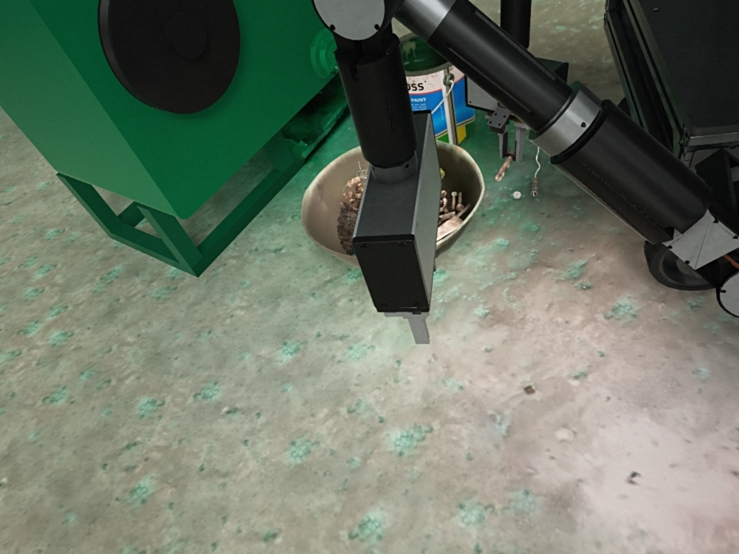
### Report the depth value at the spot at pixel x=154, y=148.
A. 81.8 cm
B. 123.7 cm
A

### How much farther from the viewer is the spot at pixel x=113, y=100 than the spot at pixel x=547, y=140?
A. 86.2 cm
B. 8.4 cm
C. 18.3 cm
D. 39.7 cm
D

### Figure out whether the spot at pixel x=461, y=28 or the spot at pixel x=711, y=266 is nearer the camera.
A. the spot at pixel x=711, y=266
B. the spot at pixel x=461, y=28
B

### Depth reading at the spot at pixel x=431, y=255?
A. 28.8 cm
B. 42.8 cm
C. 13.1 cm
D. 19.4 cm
B

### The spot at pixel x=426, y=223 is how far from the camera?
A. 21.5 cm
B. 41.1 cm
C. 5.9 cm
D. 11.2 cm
B

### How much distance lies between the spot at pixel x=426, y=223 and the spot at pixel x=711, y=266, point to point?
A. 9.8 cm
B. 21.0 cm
B

